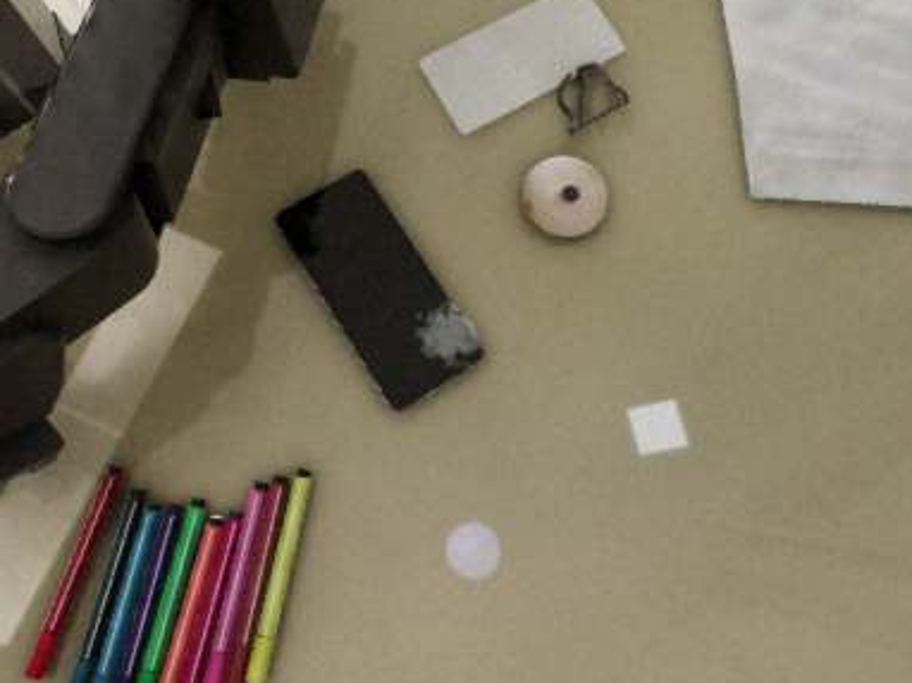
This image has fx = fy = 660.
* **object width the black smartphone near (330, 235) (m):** 0.072
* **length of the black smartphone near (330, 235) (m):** 0.161
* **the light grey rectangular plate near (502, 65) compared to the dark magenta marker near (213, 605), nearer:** dark magenta marker
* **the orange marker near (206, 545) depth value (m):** 0.412
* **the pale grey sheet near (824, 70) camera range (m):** 0.506
